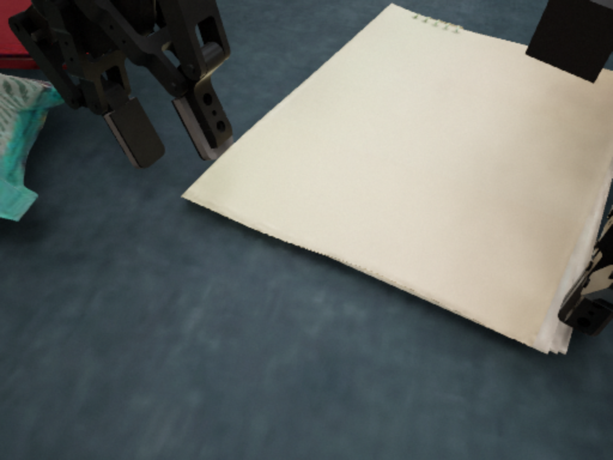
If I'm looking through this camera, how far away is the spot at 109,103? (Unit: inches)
14.7

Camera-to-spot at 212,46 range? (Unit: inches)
12.7

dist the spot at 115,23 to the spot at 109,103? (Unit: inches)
2.6

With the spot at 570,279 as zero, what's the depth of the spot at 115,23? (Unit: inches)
-2.0

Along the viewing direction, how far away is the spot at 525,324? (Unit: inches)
13.3

